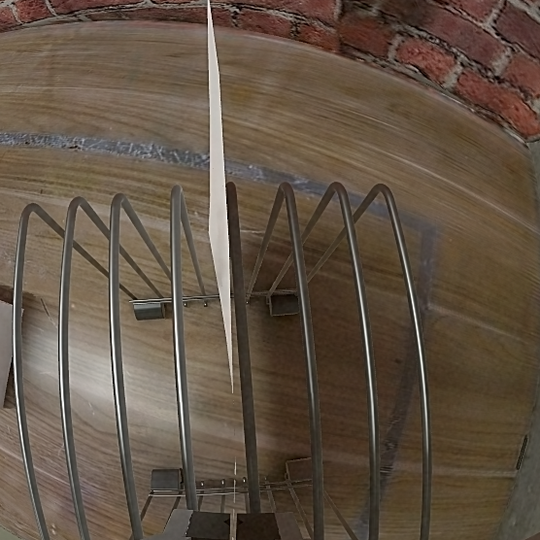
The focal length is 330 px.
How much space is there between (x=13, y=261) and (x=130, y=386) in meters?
0.196

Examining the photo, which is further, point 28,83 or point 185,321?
point 28,83

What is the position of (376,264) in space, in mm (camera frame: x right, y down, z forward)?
(112, -7, 337)

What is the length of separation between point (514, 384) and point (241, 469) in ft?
1.134

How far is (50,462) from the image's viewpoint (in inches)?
9.46

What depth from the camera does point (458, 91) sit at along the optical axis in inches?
16.88

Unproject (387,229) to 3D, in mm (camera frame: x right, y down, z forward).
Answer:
(129, -45, 349)

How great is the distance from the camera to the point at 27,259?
0.291m

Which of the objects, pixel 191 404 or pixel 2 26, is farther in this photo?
pixel 2 26

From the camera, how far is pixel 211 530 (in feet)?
0.183

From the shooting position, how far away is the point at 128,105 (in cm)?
35.5

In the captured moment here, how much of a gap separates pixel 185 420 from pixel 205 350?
8.35 inches

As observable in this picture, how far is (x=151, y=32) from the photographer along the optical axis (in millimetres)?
399

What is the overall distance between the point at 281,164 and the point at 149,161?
145 millimetres

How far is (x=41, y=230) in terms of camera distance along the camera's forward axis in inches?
11.86

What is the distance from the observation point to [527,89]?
357 millimetres

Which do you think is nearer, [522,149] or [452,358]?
[452,358]
